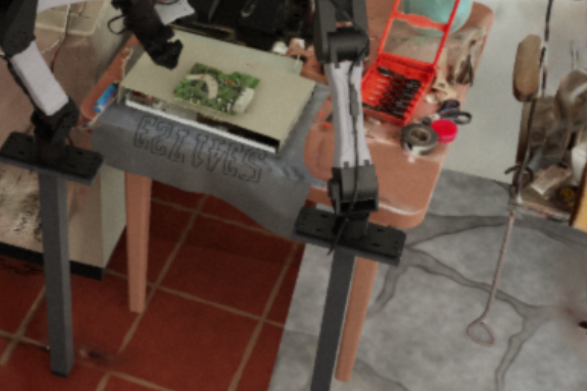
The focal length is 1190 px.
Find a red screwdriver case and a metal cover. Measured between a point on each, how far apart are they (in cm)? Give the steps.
Red screwdriver case: at (417, 12), depth ≈ 269.2 cm
Metal cover: at (265, 108), depth ≈ 249.3 cm
Gap across the image ≈ 42.0 cm
Depth gap = 269.2 − 249.3 = 19.9 cm
Straight-line distance = √(gap across the image² + depth gap²) = √(42.0² + 19.9²) = 46.5 cm
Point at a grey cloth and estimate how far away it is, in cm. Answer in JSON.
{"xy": [242, 180], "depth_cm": 243.0}
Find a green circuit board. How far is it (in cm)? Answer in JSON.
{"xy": [239, 92], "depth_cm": 251.2}
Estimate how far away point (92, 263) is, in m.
3.041
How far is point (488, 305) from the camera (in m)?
2.918
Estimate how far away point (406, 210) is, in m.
2.345
